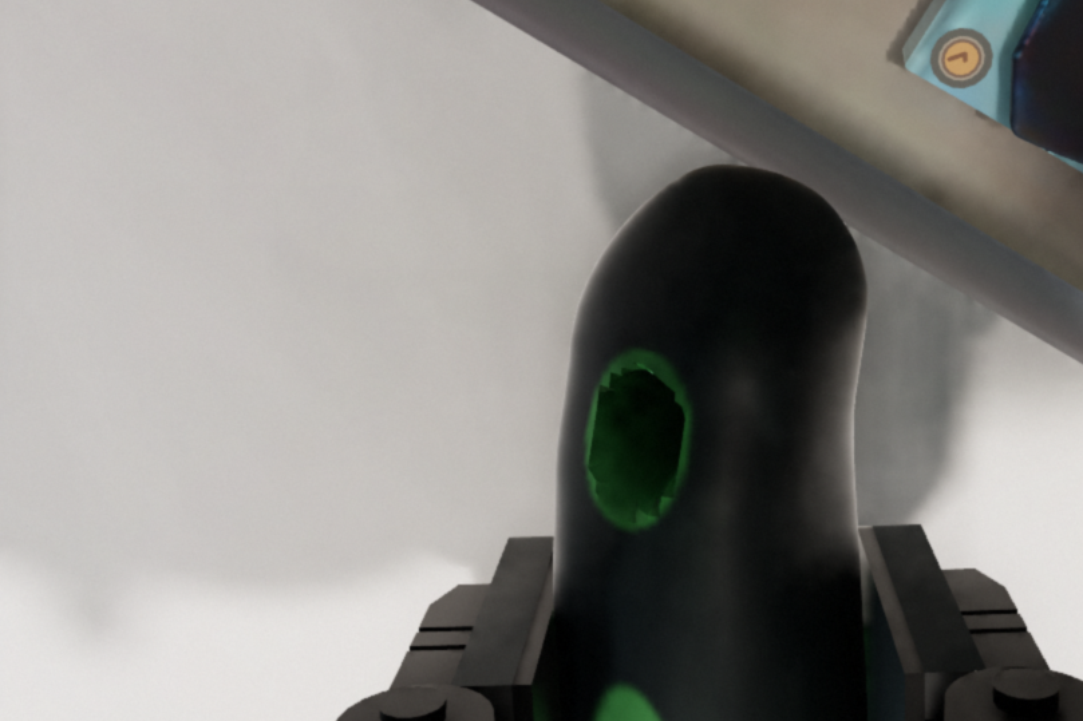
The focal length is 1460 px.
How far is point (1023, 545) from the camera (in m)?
0.177
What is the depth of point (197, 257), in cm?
17.3
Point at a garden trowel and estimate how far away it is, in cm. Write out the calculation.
Position in the image: (763, 653)
Opposite edges: (553, 552), (859, 549)
Size in pixels = √((859 - 553)² + (552 - 549)²) = 306 px
Real size ≈ 2.8 cm
Depth = focal length · real size / size in pixels = 1460 · 2.8 / 306 = 13.4 cm
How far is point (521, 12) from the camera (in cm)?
16.3
